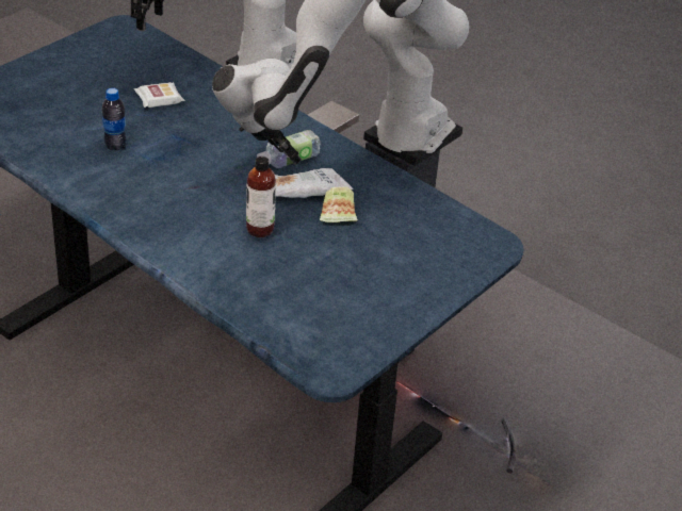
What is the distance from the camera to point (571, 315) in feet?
13.367

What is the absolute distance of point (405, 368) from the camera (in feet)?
12.609

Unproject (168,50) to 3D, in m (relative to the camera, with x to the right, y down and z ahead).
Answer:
(-0.488, -0.581, 3.730)

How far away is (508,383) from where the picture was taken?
3820 mm

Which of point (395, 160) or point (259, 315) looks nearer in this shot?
point (259, 315)

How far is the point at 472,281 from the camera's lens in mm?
3004

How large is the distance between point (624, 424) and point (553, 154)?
134.5 cm

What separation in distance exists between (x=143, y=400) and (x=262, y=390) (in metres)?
0.336

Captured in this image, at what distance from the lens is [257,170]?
9.788 ft

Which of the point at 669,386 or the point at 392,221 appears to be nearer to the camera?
the point at 392,221

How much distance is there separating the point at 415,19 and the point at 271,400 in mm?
1207

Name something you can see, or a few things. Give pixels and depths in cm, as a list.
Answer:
- yellow green snack packet (341, 207): 314.7 cm
- brown tea drink bottle (259, 213): 303.0 cm
- white snack packet (147, 94): 349.0 cm
- dark cola drink bottle (117, 109): 324.8 cm

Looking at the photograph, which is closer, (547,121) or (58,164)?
(58,164)

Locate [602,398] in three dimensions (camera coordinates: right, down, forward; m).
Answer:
(0.754, 0.413, 3.795)

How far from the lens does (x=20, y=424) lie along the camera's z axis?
3.583 m

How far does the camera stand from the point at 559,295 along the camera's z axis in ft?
13.607

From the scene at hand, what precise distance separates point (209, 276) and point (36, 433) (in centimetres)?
90.6

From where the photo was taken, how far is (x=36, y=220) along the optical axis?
4287 millimetres
